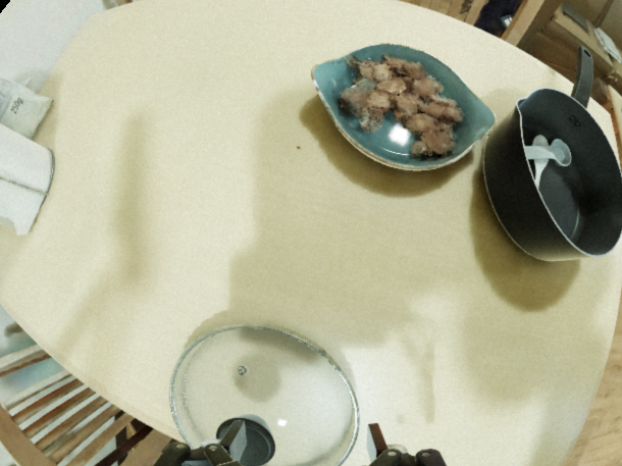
Centering the claw on the bowl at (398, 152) means moving it 0.10 meters to the right and 0.25 meters up.
Centering the claw on the spot at (429, 211) means moving it 0.13 meters to the right and 0.19 meters up.
Centering the claw on the spot at (325, 339) means moving it 0.02 meters to the right and 0.05 meters up.
Centering the claw on the spot at (416, 79) means moving it 0.12 meters to the right and 0.34 meters up.
